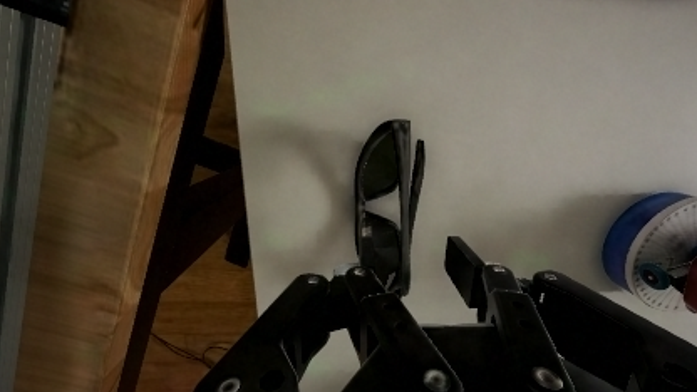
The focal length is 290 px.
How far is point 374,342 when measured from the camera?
0.094 metres

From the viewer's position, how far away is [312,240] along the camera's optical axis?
24.9 centimetres

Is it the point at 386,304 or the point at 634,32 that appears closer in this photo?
the point at 386,304

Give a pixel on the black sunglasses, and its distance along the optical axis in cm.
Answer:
(392,272), 23.4 cm

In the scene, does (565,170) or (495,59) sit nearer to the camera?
(495,59)

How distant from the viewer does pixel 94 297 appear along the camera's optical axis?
0.801 feet

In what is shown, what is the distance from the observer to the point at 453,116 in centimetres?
22.0

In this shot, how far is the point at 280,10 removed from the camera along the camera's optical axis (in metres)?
0.204

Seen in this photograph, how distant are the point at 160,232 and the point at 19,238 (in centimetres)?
8.4

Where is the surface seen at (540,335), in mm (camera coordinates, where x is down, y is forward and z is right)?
(38, 74, 53)

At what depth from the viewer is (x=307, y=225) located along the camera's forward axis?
0.245m

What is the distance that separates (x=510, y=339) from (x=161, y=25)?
250 millimetres

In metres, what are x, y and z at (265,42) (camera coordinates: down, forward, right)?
(-0.108, 0.210, -0.057)

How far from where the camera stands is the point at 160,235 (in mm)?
283

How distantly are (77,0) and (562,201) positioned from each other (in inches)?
14.77

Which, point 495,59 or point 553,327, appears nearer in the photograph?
point 553,327

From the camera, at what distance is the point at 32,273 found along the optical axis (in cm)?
23.8

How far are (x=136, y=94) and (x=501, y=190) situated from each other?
28.0cm
